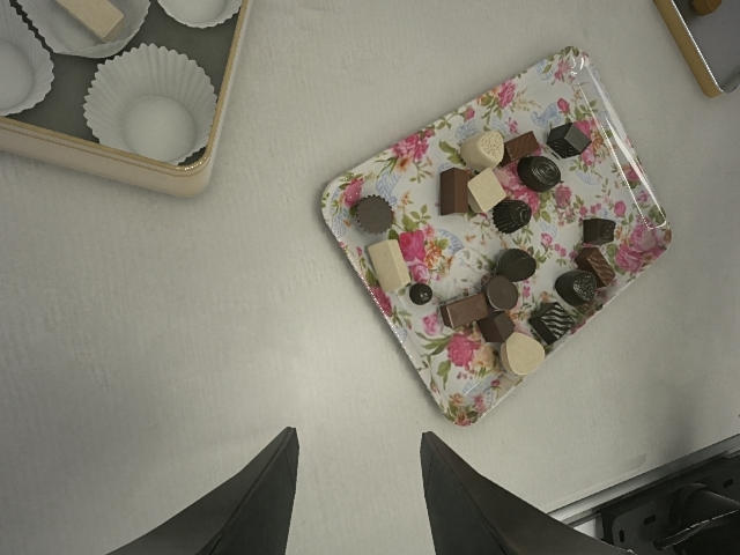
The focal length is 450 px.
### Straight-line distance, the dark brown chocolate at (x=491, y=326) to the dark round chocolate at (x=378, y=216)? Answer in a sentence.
The segment joining the dark brown chocolate at (x=491, y=326) and the dark round chocolate at (x=378, y=216) has a length of 4.8 inches.

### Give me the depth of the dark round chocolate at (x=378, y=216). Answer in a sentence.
The photo places the dark round chocolate at (x=378, y=216) at a depth of 12.5 inches.

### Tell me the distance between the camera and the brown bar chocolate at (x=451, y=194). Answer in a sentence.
Measured from the camera, the brown bar chocolate at (x=451, y=194) is 13.3 inches away.

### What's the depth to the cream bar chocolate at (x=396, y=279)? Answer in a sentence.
Relative to the camera, the cream bar chocolate at (x=396, y=279) sits at a depth of 12.3 inches.

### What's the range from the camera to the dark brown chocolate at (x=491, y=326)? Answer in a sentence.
From where the picture was taken, the dark brown chocolate at (x=491, y=326) is about 13.5 inches away.

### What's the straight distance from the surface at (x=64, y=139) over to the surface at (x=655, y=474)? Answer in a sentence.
The segment joining the surface at (x=64, y=139) and the surface at (x=655, y=474) has a length of 21.1 inches.

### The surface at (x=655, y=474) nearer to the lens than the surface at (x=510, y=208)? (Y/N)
N.

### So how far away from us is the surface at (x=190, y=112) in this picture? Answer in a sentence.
The range from the camera to the surface at (x=190, y=112) is 11.3 inches.

